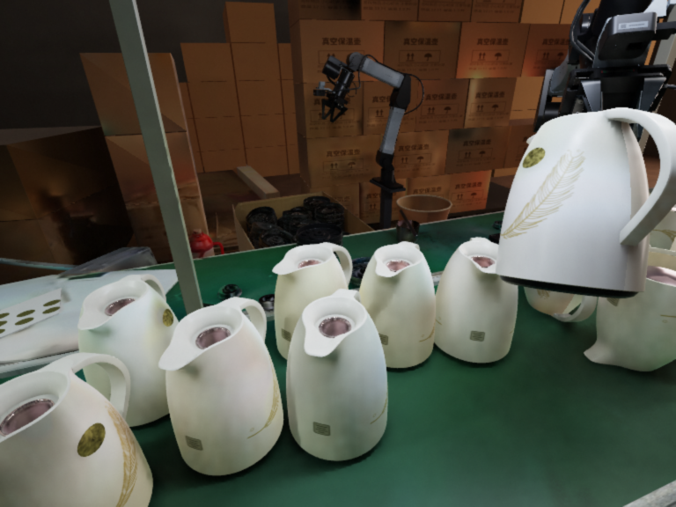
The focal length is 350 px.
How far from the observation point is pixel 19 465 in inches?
12.21

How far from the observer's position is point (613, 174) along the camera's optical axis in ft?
1.164

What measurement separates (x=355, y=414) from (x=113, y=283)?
0.411 meters

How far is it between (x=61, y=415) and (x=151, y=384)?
0.183m

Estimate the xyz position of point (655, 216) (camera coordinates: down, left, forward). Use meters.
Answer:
(-0.034, -0.297, 0.328)

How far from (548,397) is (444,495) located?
25.6 centimetres

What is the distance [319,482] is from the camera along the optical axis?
0.458m

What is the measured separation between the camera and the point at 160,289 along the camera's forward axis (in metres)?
0.627

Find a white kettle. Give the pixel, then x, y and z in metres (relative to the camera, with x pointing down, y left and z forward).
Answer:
[585,205], at (-0.049, -0.252, 0.357)

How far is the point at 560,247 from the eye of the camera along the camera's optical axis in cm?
36.5

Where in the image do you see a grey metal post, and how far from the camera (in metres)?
[167,187], 0.620 metres

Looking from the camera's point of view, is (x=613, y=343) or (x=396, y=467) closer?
(x=396, y=467)

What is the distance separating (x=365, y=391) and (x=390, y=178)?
1326mm

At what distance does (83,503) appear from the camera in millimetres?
345

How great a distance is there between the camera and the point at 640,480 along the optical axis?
1.483 ft

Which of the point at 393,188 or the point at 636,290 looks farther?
the point at 393,188

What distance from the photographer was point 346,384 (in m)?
0.427

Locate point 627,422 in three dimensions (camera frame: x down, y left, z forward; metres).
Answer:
(0.255, -0.435, 0.527)

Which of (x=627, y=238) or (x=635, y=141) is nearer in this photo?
(x=627, y=238)
